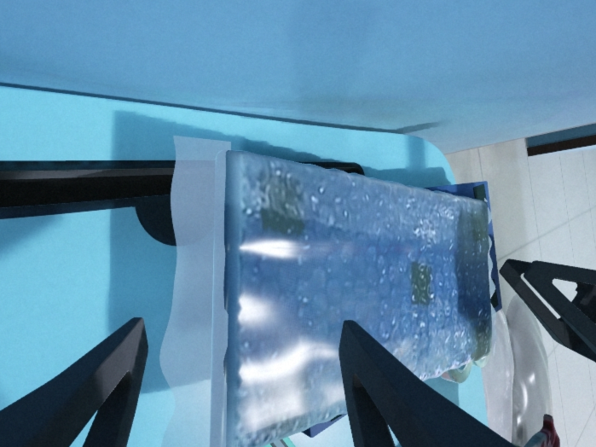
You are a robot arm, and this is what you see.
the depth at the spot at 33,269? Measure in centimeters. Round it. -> 12 cm
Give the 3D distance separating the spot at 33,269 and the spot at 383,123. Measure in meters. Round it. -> 0.26 m
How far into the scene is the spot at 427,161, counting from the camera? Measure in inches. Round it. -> 13 in
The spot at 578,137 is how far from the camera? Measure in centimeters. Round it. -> 128 cm
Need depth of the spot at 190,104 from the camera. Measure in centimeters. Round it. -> 18 cm
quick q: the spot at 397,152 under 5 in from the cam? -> nope
